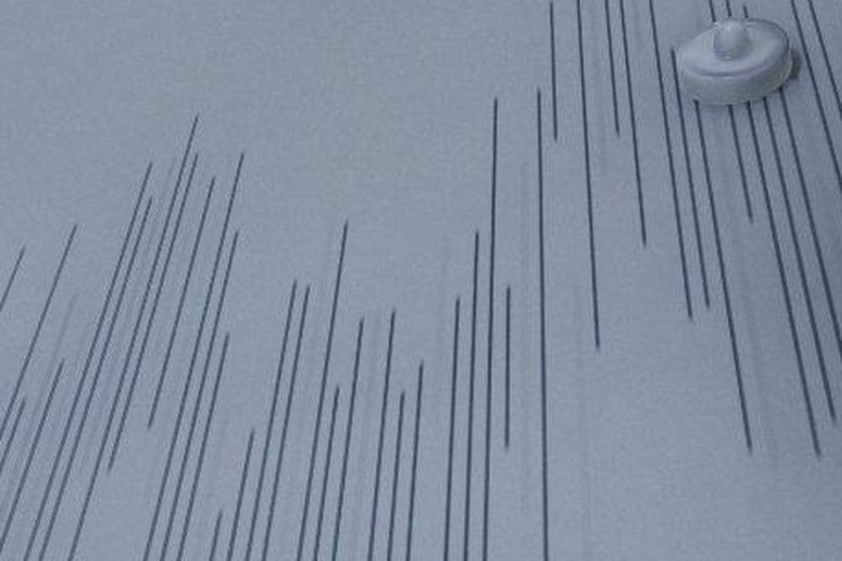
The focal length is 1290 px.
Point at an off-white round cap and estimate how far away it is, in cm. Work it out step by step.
Pixel: (712, 66)
Edge pixels: (730, 18), (738, 102)
Apparent size = sqrt((738 - 730)^2 + (102 - 18)^2) = 84 px
Physical size: about 2.3 cm
Depth = focal length * physical size / apparent size = 1290 * 2.3 / 84 = 35.3 cm
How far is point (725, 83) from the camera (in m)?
0.352
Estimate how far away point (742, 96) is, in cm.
35.3
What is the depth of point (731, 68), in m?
0.353
